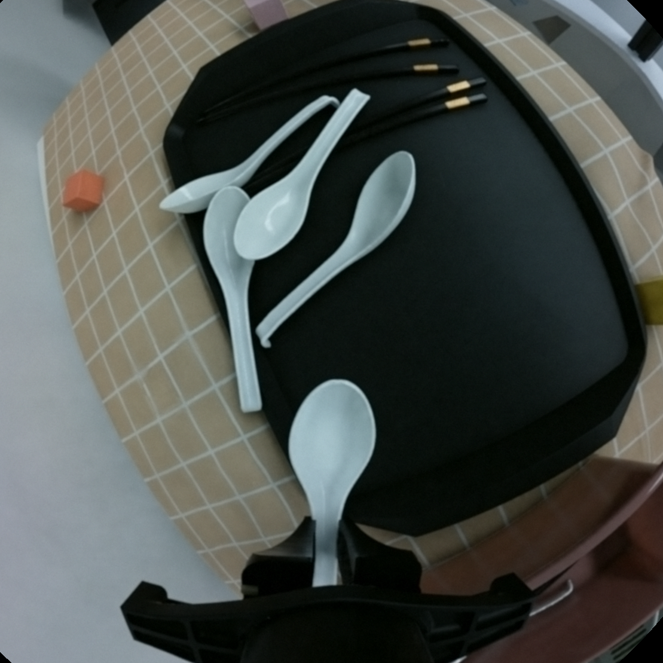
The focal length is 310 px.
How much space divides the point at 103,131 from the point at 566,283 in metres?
0.505

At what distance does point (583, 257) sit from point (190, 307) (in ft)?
1.027

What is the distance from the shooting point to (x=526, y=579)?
0.113 meters

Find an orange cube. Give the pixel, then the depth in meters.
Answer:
(82, 184), 0.225 meters

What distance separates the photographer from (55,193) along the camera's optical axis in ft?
0.897

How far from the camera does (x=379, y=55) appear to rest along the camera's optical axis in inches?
7.57

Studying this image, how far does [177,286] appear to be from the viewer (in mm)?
239

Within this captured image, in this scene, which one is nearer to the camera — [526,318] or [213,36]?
[526,318]

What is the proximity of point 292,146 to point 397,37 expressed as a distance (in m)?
0.154

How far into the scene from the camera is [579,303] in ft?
0.586

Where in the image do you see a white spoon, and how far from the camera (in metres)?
(324,432), 0.150 metres

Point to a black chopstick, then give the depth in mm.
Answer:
(437, 95), 182 mm

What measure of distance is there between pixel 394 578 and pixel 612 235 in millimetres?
256

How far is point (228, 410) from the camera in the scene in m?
0.235

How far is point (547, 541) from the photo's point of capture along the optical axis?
0.460 ft

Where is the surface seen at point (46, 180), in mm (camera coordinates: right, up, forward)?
(-413, 221, 279)

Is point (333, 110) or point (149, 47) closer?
point (333, 110)

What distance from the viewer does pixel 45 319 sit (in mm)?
242

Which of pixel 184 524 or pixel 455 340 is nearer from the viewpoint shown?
pixel 455 340

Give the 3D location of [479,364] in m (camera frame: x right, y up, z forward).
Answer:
(0.101, -0.022, 0.195)
